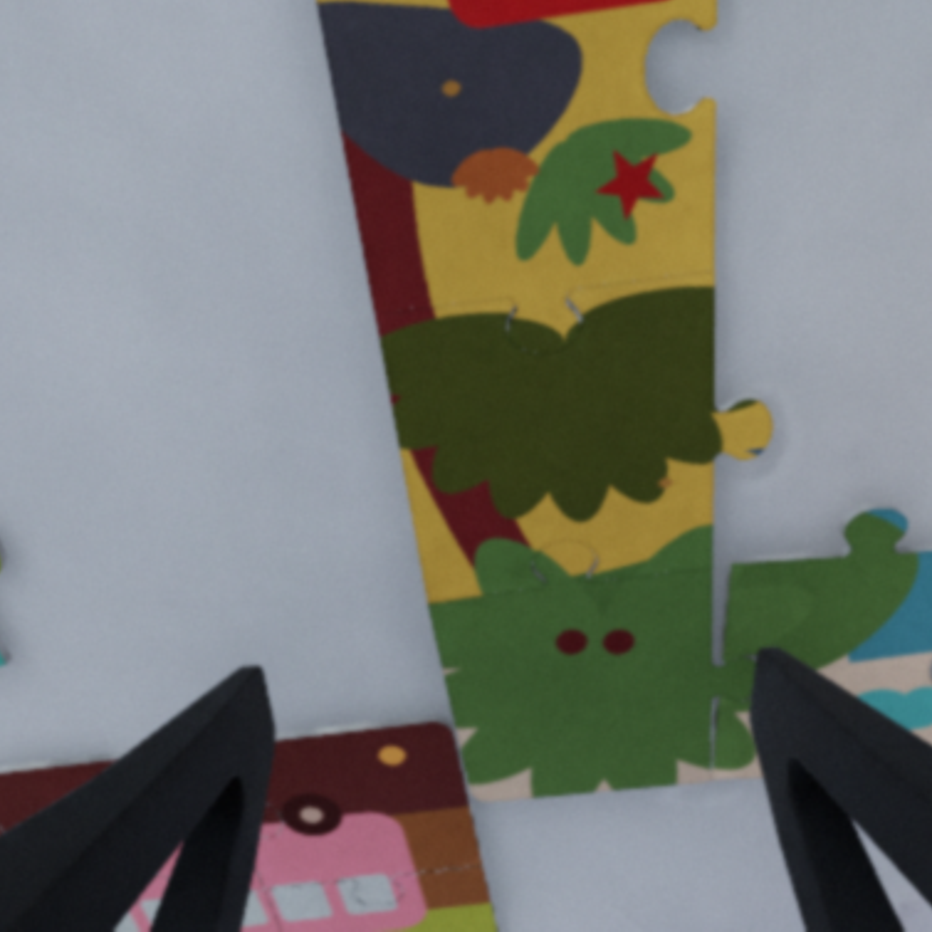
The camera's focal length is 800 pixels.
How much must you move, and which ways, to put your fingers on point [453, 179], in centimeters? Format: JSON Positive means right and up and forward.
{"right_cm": -0.8, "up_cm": 6.7, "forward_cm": 3.3}

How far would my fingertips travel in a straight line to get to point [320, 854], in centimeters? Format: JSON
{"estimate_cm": 9.7}

